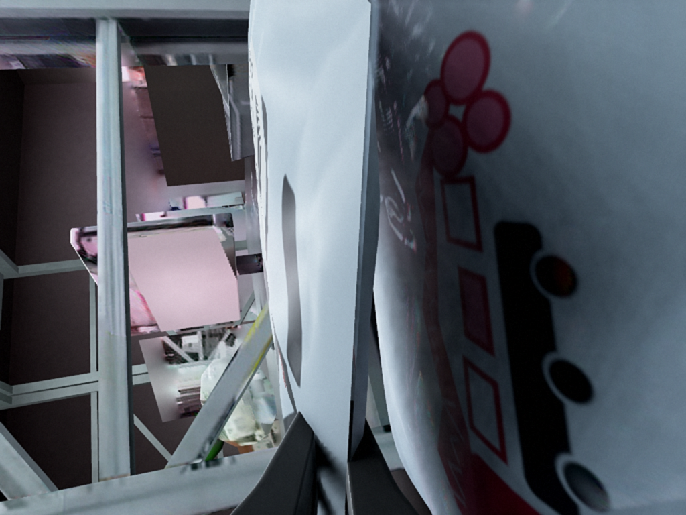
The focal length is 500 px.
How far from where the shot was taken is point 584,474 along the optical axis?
100 millimetres

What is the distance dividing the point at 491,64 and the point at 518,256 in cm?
4.6

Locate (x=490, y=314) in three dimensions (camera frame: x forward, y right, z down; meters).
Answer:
(0.125, 0.037, 0.014)

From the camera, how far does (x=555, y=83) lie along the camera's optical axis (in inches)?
3.82

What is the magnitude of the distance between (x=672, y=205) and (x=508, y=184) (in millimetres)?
38

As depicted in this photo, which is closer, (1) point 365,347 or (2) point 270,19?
(1) point 365,347

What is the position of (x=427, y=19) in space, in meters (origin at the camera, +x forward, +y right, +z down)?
(0.153, 0.026, -0.073)

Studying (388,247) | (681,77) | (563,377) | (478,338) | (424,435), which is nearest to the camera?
(681,77)

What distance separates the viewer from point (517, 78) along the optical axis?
4.23 inches

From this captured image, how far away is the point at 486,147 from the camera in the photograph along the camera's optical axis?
121mm

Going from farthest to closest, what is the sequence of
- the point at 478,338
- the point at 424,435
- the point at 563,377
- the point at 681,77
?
1. the point at 424,435
2. the point at 478,338
3. the point at 563,377
4. the point at 681,77

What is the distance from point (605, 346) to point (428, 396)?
10.2cm

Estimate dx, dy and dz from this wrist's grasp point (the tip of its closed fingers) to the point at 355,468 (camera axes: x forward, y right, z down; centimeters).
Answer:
(-3.2, 0.5, -0.2)

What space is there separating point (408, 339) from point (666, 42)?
0.160 m

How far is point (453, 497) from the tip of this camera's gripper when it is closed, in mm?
69

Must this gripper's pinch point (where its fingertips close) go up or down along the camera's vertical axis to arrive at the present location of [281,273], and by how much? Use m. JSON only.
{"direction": "up", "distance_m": 0.035}

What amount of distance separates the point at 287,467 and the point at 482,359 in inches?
2.56

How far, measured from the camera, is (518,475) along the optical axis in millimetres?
119

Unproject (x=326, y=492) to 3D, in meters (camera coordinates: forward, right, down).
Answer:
(0.106, -0.003, 0.050)

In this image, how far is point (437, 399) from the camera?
171 mm

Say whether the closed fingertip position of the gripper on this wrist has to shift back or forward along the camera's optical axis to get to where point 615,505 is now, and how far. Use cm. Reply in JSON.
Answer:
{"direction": "back", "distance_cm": 2.5}

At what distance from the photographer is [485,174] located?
122 millimetres

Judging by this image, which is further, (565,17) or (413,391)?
(413,391)

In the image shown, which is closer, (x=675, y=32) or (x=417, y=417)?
(x=675, y=32)

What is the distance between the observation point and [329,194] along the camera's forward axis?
6.3 cm

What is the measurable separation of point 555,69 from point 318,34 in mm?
56

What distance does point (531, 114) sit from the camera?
0.104m
